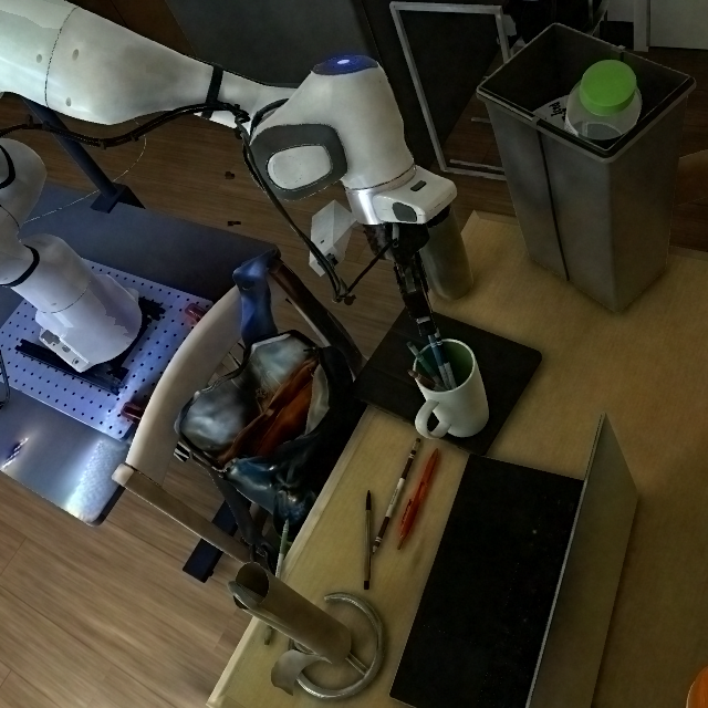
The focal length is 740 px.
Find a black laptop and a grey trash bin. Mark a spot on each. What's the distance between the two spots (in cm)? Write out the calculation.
Black laptop: at (541, 550), depth ≈ 97.6 cm
Grey trash bin: at (580, 231), depth ≈ 103.1 cm
Offset across the image ≈ 43.3 cm
Depth offset = 103.1 − 97.6 = 5.5 cm
Distance = √(offset across the image² + depth offset²) = √(43.3² + 5.5²) = 43.6 cm
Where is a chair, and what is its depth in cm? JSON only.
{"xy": [202, 344], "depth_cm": 125.3}
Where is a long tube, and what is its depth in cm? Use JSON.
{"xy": [313, 632], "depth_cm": 88.2}
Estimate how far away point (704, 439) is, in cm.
100.0
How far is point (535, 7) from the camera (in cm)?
222.9
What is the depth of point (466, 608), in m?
0.97
